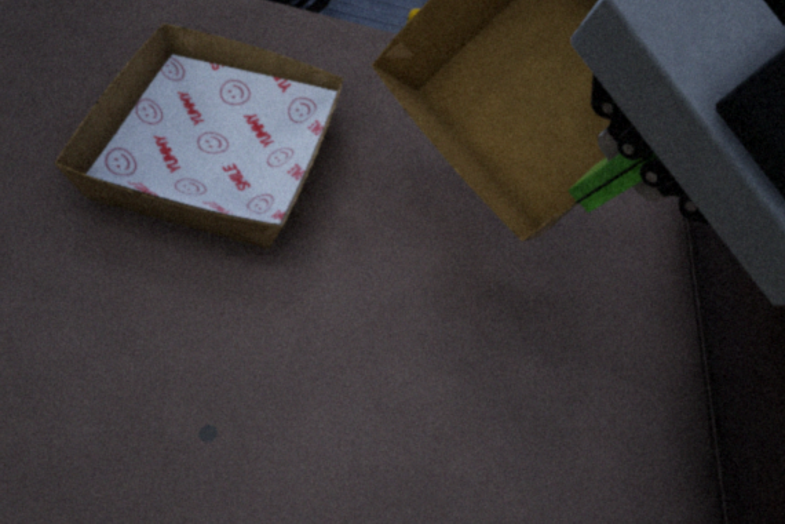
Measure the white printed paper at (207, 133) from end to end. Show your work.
Actual size ≈ 11.5 cm
Edge pixels: (129, 114), (309, 159)
Size in the image = sqrt((309 - 129)^2 + (159 - 114)^2) = 186 px
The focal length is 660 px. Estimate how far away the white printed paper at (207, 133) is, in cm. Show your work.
Depth = focal length * actual size / size in the image = 660 * 11.5 / 186 = 40.8 cm
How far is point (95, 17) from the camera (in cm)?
48.2
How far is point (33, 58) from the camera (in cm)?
44.3
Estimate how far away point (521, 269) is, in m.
0.438
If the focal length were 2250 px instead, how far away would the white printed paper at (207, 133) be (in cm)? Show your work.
Depth = focal length * actual size / size in the image = 2250 * 11.5 / 186 = 139.1 cm
